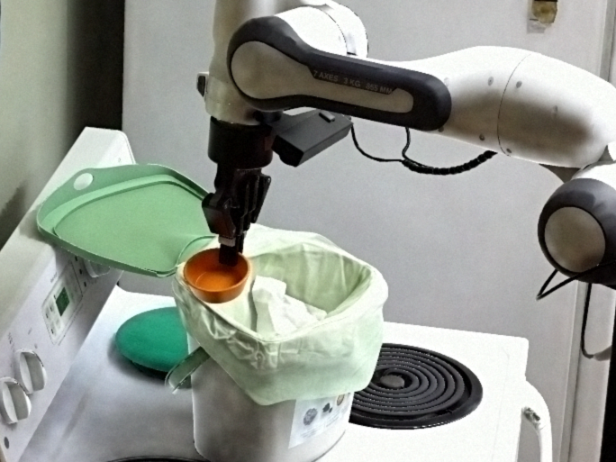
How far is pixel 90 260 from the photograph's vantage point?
9.595 ft

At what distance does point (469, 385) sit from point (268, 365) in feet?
1.53

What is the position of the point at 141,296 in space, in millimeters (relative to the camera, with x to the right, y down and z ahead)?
(-234, 92, 3377)

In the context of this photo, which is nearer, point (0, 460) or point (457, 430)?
point (0, 460)

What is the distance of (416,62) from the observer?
2486mm

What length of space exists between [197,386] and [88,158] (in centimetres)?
42.8

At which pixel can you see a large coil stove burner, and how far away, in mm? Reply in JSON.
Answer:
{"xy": [377, 394], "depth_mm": 3129}

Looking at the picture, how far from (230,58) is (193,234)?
0.53 metres

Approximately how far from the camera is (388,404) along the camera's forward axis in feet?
10.19

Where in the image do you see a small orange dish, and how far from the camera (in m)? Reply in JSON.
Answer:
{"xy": [204, 282], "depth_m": 2.763}

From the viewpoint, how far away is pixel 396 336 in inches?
130.65

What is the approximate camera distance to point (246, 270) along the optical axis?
9.009 ft

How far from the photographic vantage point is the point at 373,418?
10.103 feet

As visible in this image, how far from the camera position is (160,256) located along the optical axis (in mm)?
2970

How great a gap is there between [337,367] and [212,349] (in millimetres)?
157

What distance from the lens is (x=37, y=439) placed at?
9.731 feet

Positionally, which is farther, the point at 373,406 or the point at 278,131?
the point at 373,406

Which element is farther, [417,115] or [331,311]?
[331,311]

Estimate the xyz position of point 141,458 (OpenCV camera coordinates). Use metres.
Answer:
(-0.204, 0.280, 2.946)
